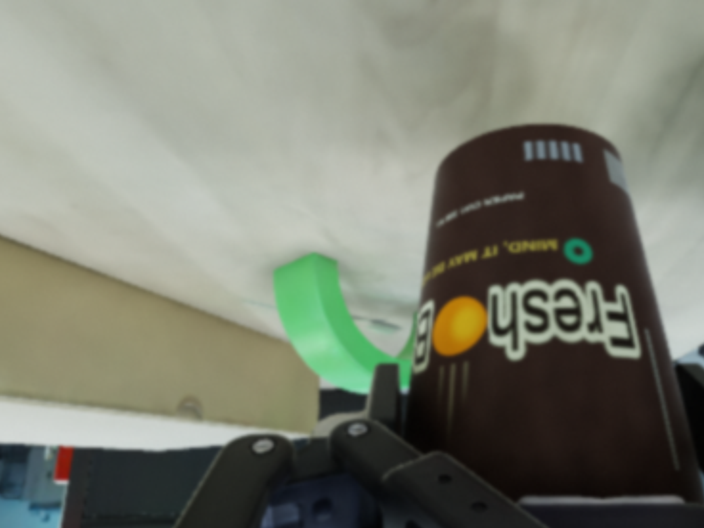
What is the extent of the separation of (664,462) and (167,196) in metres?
0.240

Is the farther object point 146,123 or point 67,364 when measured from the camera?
point 67,364

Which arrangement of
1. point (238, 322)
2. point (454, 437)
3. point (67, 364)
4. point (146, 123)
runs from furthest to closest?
point (238, 322) → point (67, 364) → point (146, 123) → point (454, 437)

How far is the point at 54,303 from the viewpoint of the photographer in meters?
0.342

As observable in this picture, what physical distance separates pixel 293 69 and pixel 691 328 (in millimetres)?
423

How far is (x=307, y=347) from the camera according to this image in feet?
1.120

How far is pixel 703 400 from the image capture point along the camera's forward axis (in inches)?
4.98

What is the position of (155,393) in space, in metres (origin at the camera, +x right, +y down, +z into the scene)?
(-0.127, 0.088, 0.386)

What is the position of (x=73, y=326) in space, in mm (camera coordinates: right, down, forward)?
(-157, 38, 349)

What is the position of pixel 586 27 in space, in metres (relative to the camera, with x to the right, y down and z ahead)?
(0.072, -0.071, 0.164)

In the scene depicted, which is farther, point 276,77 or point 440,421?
point 276,77

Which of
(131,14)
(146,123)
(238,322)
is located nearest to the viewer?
(131,14)

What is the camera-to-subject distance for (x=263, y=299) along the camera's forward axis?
41.1 cm

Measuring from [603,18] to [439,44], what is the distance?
0.050 m

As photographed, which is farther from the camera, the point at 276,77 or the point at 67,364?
the point at 67,364

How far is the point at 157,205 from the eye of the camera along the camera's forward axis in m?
0.288

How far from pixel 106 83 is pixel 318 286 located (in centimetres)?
14.8

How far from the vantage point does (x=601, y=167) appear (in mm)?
145

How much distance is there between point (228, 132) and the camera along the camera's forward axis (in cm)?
22.9

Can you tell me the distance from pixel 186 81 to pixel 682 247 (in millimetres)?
269

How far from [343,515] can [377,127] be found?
14.9 cm

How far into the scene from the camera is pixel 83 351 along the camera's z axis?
0.350 meters

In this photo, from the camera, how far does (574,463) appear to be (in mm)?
105
